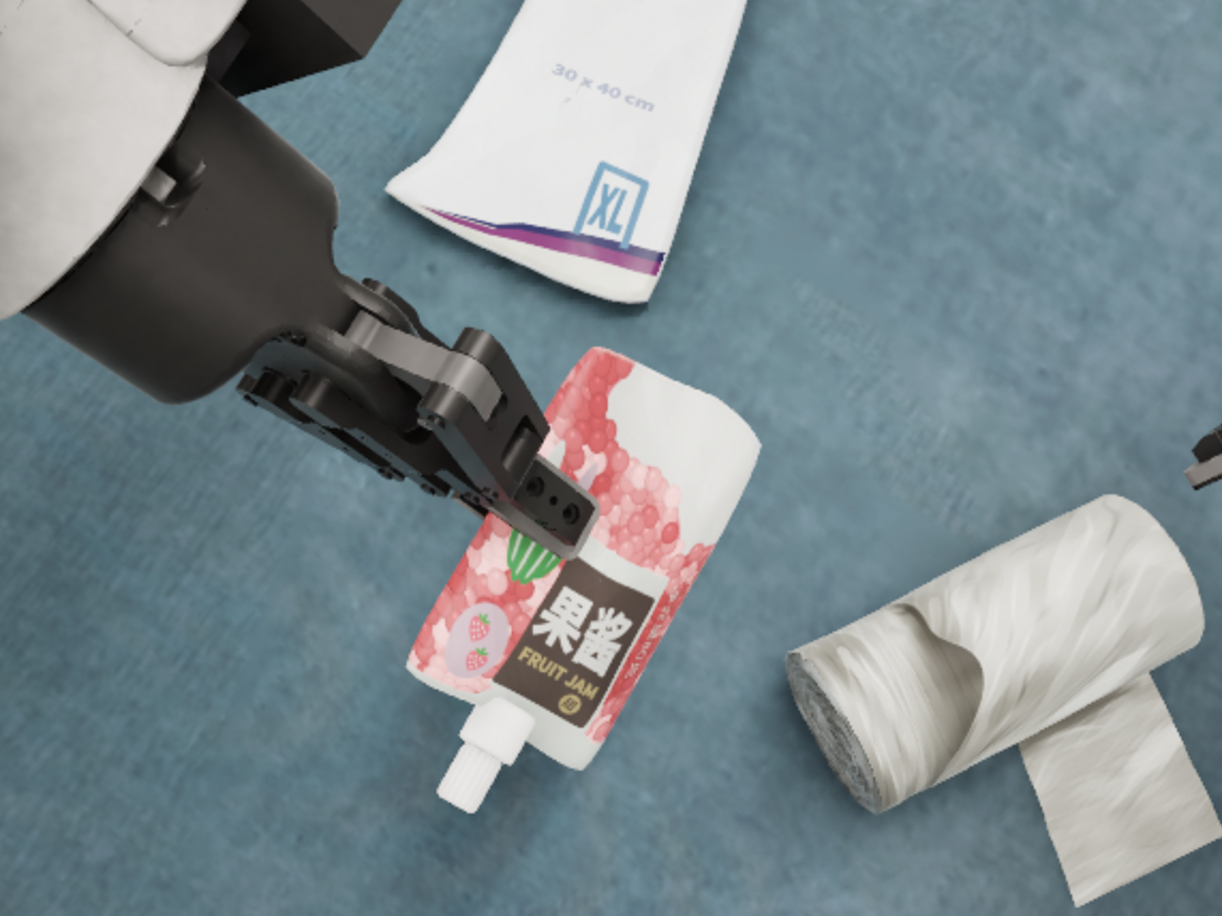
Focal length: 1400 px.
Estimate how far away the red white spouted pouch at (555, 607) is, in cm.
45.9
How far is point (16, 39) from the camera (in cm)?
29.1
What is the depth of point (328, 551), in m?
0.566
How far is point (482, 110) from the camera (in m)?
0.604
